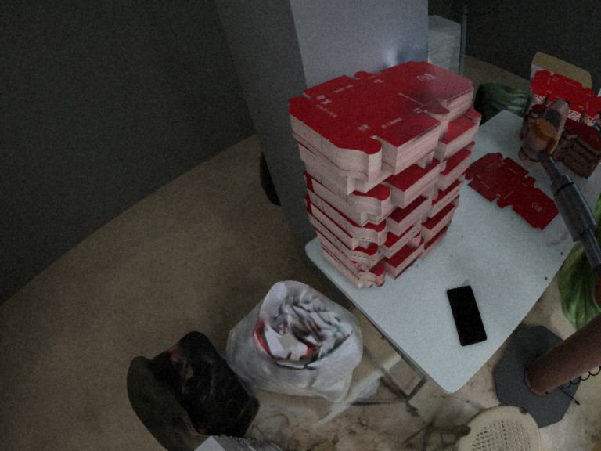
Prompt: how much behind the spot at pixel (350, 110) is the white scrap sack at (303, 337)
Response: That's about 0.347 m.

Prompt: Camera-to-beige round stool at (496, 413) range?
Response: Approximately 0.737 m.

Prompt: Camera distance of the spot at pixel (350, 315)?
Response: Around 0.924 m.

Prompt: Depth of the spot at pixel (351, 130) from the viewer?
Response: The camera is 0.482 m from the spot at pixel (351, 130).

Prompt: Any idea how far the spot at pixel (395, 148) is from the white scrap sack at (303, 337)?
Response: roughly 0.634 m

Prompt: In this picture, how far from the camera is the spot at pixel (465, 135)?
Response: About 0.531 m from the camera.

